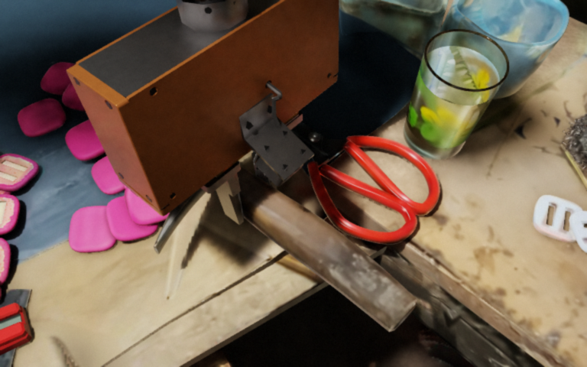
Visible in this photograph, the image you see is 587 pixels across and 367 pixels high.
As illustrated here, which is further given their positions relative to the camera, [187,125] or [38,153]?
[38,153]

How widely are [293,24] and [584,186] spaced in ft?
1.02

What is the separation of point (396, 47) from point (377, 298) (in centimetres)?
25.8

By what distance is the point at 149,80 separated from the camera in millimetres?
240

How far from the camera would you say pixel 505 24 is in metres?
0.55

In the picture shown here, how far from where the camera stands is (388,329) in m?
0.33

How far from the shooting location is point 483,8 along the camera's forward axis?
555 millimetres

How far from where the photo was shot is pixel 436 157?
462 mm

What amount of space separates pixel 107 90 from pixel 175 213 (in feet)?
0.50

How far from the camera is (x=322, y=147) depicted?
0.45m

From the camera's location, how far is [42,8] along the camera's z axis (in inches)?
22.85

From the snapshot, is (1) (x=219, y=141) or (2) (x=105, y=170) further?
(2) (x=105, y=170)

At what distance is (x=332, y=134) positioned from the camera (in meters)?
0.47

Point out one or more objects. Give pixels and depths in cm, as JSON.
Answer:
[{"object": "red handled scissors", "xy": [389, 198], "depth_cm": 42.2}, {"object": "drinking glass", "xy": [449, 73], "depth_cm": 45.2}, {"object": "hammer", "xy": [309, 245], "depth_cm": 35.2}]

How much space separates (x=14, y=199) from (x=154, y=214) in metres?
0.12

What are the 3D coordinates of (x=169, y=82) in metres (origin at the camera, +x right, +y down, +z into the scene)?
(-0.059, -0.048, 0.245)

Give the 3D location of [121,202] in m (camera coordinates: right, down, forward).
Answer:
(-0.143, 0.015, 0.430)
